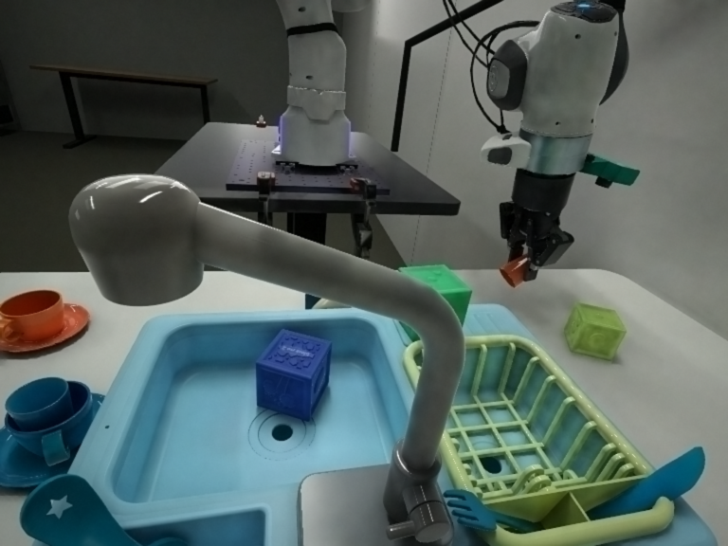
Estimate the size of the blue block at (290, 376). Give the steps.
Physical size ≈ 7.4 cm
Opposite edges: (280, 413), (303, 334)
Size in the image = √((303 - 280)² + (413 - 334)²) = 82 px
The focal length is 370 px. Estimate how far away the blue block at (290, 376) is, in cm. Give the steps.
Distance = focal length · physical size / size in the image = 370 · 7.4 / 82 = 33.4 cm
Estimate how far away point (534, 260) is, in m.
0.559
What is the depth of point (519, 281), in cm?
59.2
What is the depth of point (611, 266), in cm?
81.7
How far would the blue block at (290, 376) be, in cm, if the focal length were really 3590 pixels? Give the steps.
Distance = focal length · physical size / size in the image = 3590 · 7.4 / 82 = 324.0 cm
